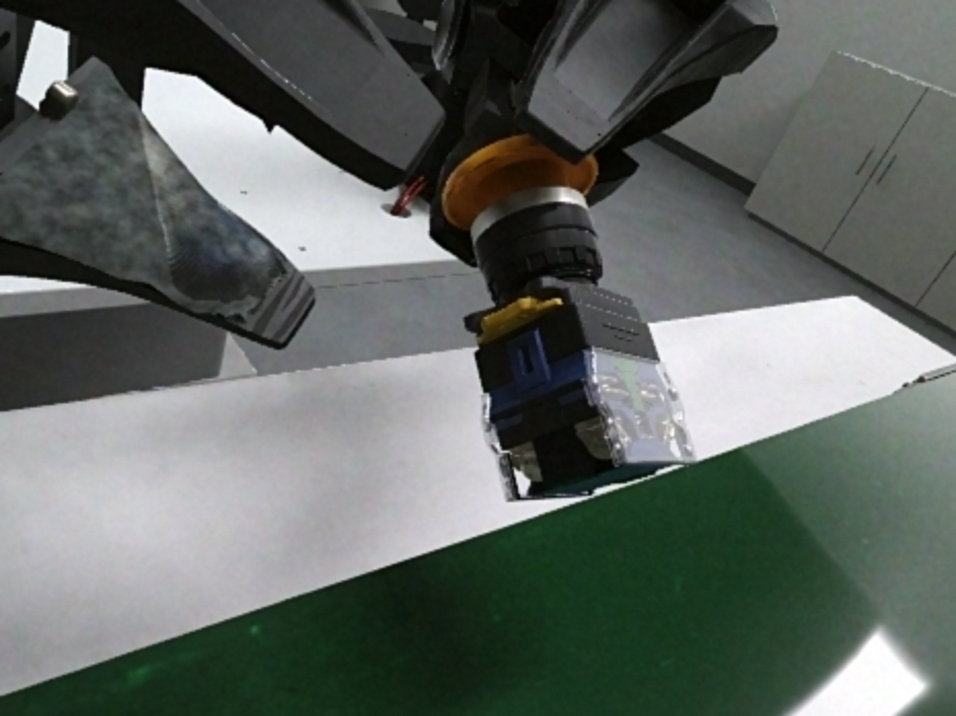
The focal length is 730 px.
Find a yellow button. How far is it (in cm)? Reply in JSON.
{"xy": [537, 356], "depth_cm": 14.3}
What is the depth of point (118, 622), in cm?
22.8
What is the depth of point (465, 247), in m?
0.183
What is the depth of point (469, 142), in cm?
20.1
